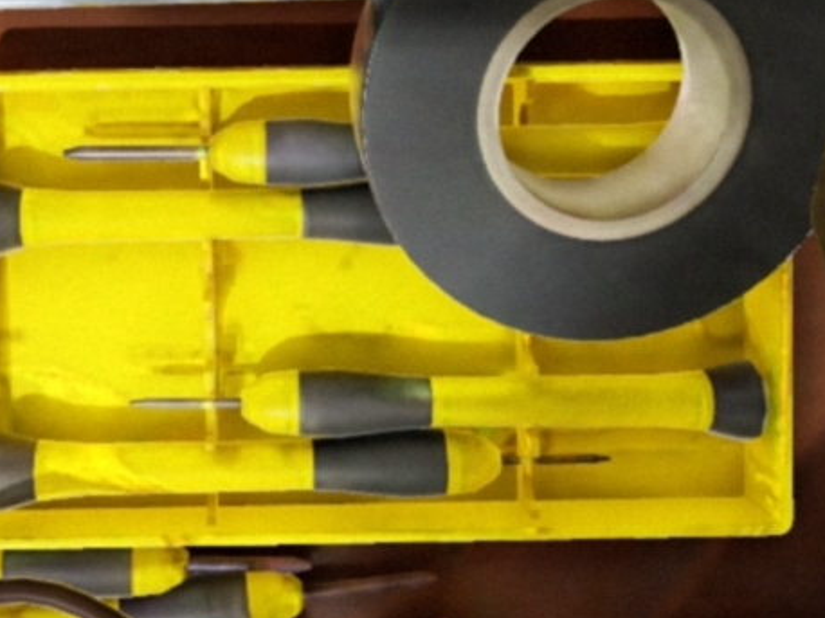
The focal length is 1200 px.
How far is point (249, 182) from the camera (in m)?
0.199
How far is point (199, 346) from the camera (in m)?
0.208
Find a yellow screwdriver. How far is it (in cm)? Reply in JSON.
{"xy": [222, 600], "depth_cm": 20.2}
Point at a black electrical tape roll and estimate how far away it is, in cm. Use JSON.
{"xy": [654, 242], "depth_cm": 17.7}
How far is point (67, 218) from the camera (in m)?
0.195
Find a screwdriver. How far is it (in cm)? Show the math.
Location: (431, 402)
Edges: (129, 400), (766, 400)
Apparent span = 766 - 129 = 637 px
Actual span ≈ 10.4 cm
Depth = focal length × actual span / apparent span = 1200 × 10.4 / 637 = 19.6 cm
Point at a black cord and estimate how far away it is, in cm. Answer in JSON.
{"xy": [92, 609], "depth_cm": 17.6}
